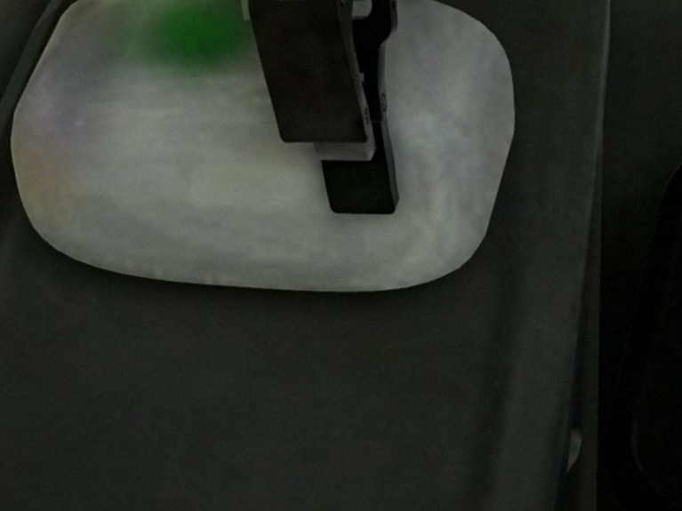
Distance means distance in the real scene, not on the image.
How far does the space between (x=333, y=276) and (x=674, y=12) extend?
1.166 ft

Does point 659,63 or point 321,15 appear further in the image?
point 659,63

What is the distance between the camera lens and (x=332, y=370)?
0.989 meters

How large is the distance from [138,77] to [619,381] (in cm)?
23.1

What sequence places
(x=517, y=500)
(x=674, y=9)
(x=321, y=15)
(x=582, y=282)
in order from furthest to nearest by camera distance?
(x=674, y=9) > (x=582, y=282) > (x=517, y=500) > (x=321, y=15)

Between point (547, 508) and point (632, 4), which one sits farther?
point (632, 4)

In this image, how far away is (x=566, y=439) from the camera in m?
1.028

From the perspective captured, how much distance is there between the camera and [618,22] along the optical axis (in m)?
1.301

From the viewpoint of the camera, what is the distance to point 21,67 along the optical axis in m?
1.145

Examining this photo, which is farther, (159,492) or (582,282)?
(582,282)

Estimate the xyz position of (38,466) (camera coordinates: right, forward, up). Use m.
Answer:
(-0.098, 0.962, -0.068)

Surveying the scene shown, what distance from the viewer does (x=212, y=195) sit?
97.2cm

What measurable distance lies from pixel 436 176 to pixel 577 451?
0.149 metres

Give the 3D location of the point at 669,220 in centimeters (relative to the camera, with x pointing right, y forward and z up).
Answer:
(12.7, 115.3, 1.3)

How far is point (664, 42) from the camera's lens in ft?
4.267

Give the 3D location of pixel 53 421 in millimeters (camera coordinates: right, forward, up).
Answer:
(-94, 978, -55)

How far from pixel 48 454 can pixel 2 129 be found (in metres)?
0.182

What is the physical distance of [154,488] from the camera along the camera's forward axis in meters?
0.951

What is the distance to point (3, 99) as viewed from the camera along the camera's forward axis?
1137 millimetres

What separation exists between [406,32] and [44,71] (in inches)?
4.77

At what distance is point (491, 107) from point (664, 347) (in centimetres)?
19.2

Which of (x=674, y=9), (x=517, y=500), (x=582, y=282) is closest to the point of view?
(x=517, y=500)

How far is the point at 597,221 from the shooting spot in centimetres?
123.3
